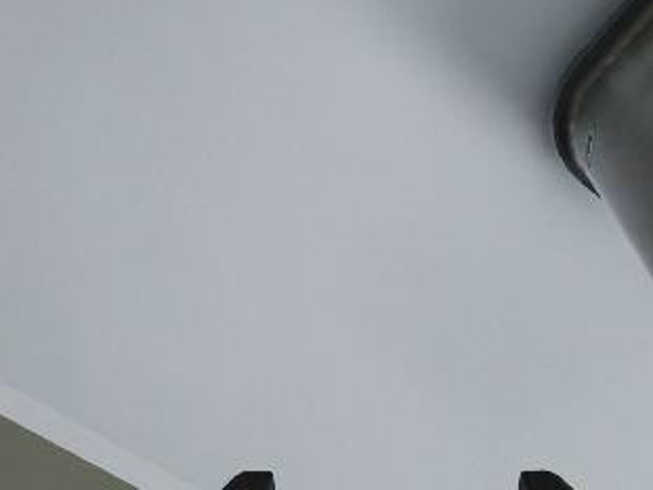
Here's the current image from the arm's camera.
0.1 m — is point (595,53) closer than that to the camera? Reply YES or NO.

NO

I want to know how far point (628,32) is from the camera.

around 0.261 m

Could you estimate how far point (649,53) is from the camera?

around 0.246 m

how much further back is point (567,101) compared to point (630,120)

around 0.036 m

